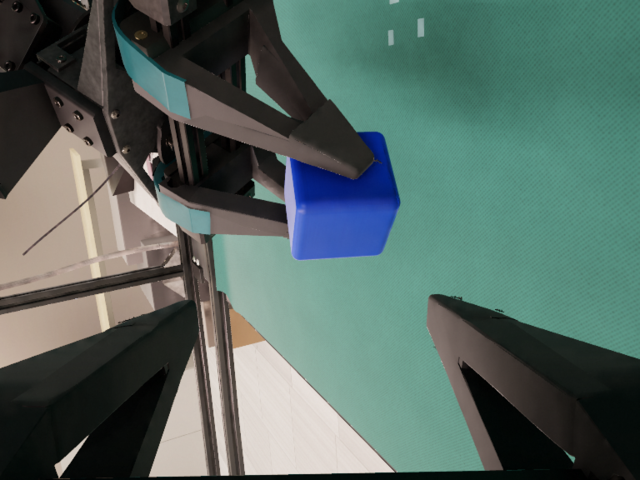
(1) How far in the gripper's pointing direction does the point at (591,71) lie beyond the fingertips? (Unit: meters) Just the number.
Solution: 0.072
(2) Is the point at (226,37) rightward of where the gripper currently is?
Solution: No
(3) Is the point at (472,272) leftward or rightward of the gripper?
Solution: right
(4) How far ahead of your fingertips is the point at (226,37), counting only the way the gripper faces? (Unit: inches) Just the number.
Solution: 3.6
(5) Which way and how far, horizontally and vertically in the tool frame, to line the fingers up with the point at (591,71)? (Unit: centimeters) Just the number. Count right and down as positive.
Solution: +10.2, -5.6
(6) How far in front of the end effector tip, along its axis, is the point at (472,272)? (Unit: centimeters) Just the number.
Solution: 10.8
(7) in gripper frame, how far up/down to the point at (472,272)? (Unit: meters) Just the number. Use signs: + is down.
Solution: +0.050
